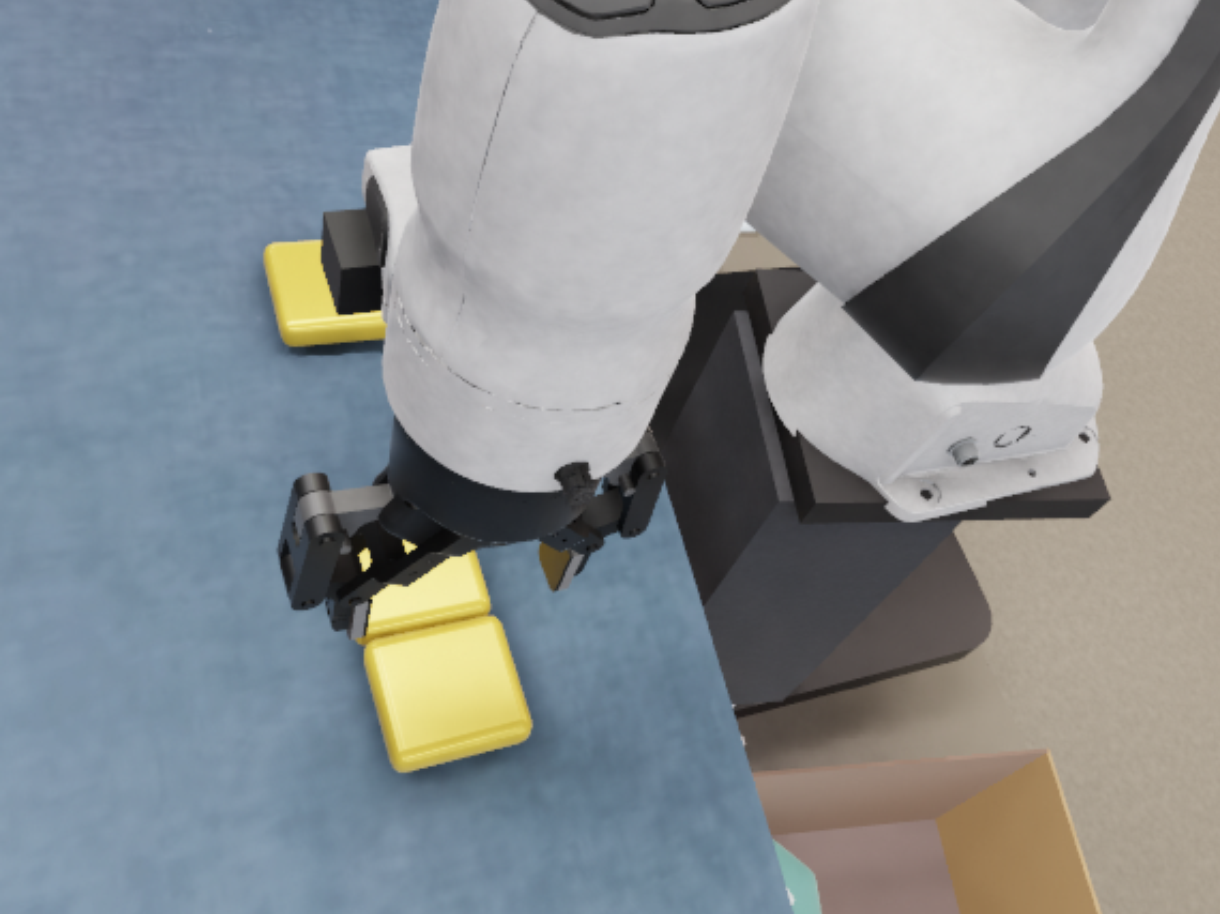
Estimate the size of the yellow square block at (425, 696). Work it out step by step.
True span: about 6.7 cm
Endpoints: (376, 709), (517, 673)
Span in the image = sqrt((517 - 376)^2 + (709 - 673)^2) = 146 px
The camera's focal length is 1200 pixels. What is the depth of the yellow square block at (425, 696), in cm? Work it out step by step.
Depth = focal length * true span / span in the image = 1200 * 6.7 / 146 = 55.1 cm
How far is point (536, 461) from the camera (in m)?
0.35
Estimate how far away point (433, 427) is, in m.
0.35
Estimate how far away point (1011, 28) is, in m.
0.31
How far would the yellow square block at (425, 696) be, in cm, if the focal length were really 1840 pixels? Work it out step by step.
Depth = focal length * true span / span in the image = 1840 * 6.7 / 146 = 84.4 cm
